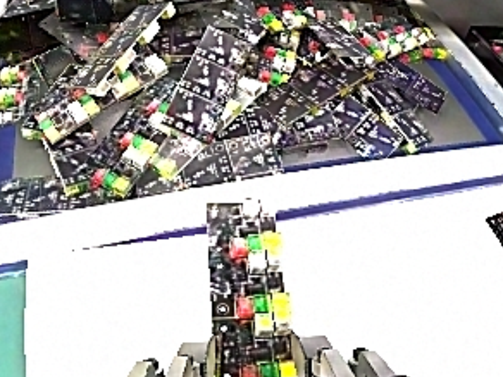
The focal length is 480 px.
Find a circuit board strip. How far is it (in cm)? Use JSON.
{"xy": [250, 360], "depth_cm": 22.5}
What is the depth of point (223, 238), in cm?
26.0
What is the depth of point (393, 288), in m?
0.30
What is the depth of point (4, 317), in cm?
28.9
